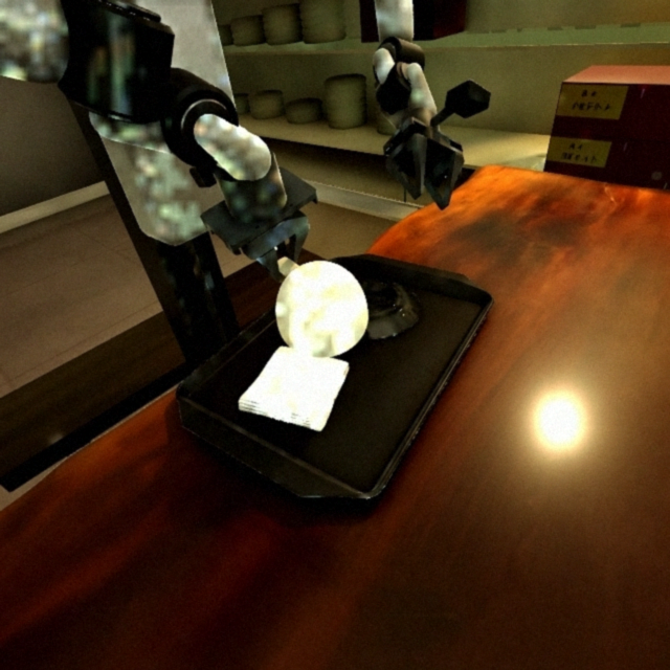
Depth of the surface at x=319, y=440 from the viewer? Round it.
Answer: It's about 48 centimetres away.
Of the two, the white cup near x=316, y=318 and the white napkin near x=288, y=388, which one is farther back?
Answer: The white napkin is deeper.
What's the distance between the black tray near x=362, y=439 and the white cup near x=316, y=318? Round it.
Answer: roughly 16 centimetres
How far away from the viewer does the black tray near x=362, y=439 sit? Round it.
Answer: I'd say 47 centimetres.
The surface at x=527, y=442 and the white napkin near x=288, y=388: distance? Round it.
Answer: Roughly 28 centimetres in a straight line.
